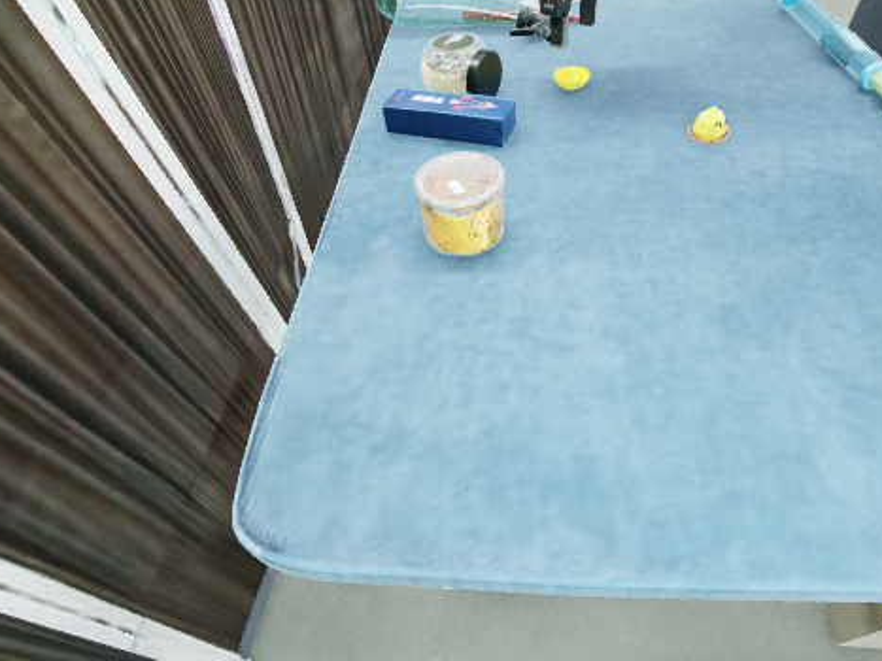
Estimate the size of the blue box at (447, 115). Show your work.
Actual span ≈ 17.1 cm
Edges: (381, 109), (515, 123)
Span in the image = √((515 − 381)² + (123 − 109)²) = 135 px
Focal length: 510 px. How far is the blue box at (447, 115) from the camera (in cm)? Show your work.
Distance = focal length × actual span / span in the image = 510 × 17.1 / 135 = 64.6 cm
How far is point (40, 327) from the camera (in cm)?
53.2
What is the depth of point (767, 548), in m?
0.31
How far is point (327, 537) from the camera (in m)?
0.34
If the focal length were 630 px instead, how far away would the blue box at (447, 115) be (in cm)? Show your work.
Distance = focal length × actual span / span in the image = 630 × 17.1 / 135 = 79.8 cm
